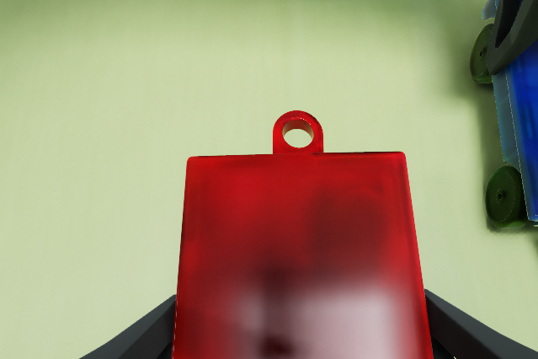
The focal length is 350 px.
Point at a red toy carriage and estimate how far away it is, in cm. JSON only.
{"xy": [298, 356], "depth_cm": 10.0}
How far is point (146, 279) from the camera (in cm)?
20.0
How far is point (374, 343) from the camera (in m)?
0.101
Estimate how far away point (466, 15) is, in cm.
26.2
